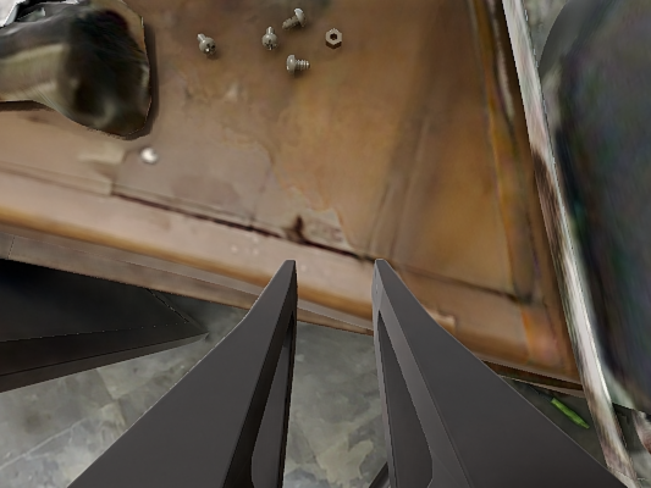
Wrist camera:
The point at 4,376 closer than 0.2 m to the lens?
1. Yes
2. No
2. No
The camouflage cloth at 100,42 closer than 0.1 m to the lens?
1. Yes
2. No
2. No
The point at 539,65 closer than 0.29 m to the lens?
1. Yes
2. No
1. Yes
